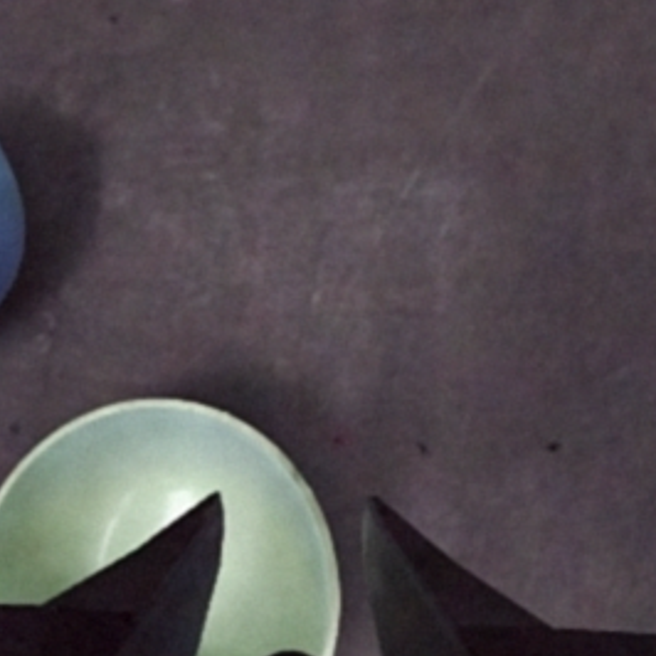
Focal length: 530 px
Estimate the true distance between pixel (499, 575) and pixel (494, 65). 23.5cm.
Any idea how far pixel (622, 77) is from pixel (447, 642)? 28.1cm.
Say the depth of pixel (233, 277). 26.3cm.
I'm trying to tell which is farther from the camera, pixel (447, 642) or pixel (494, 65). Pixel (494, 65).
